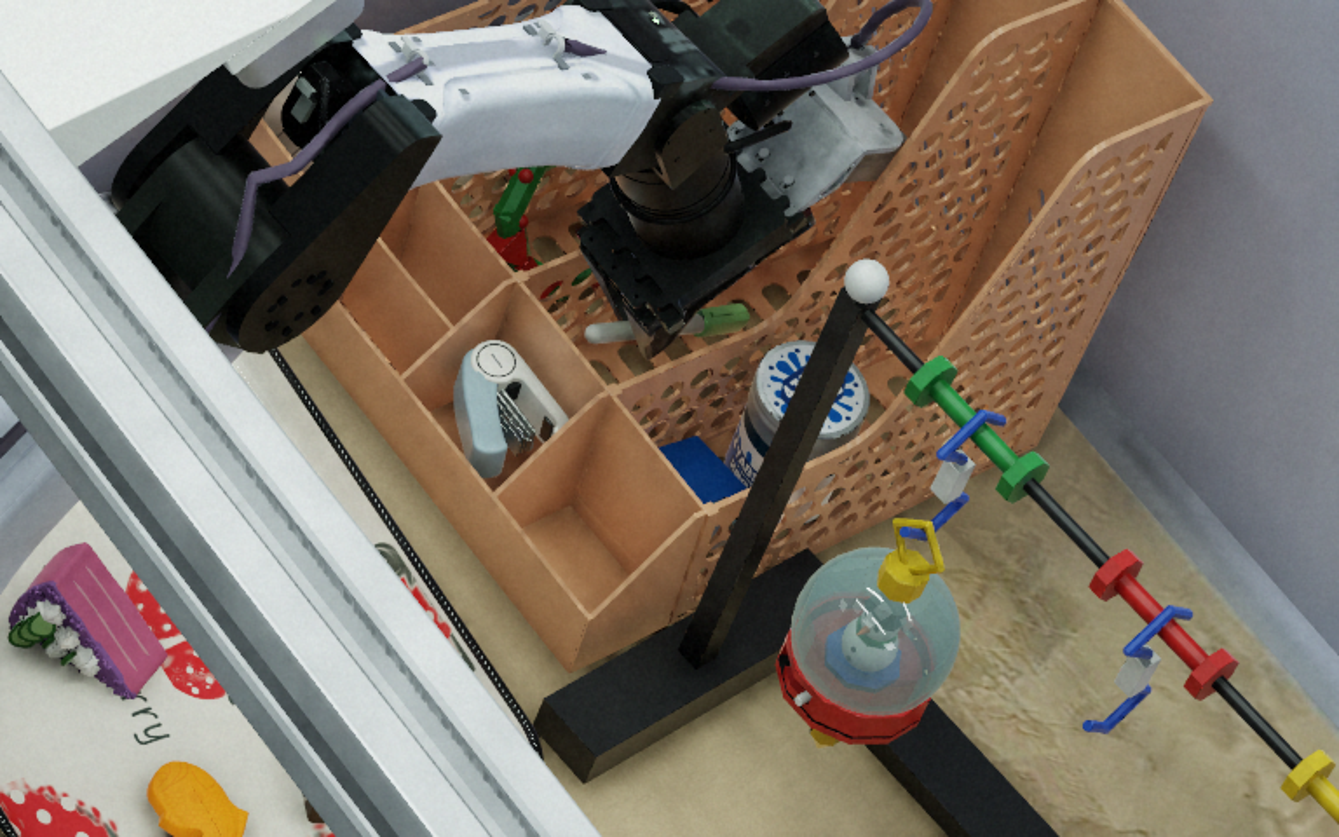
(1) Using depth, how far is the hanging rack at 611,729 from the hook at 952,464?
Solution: It comes to 1 ft.
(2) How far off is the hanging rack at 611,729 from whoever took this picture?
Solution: I'd estimate 8 ft.
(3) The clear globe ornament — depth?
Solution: 8 ft or so.
